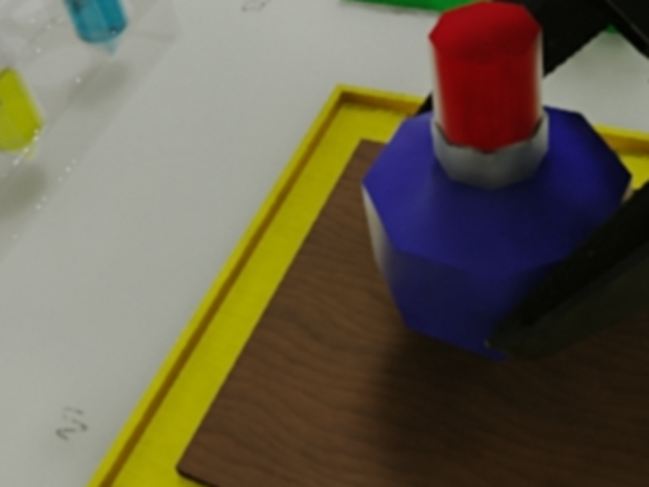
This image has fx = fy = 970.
Comparing how far pixel column 473, row 206 and pixel column 133, row 196 are from the camera, the farther is pixel column 133, row 196.
The z-distance from the camera to pixel column 121, row 141 is 0.42 meters.
The burner located at column 436, row 202 appears at a camera distance of 0.26 meters.
The cap located at column 495, row 99 lies at roughly 0.23 meters from the camera.
The distance between the lens and pixel column 99, row 143 is 0.43 meters.
Pixel column 145, row 331 sits 0.35 meters from the camera.
The camera is separated from pixel column 624, row 476 by 0.29 meters.
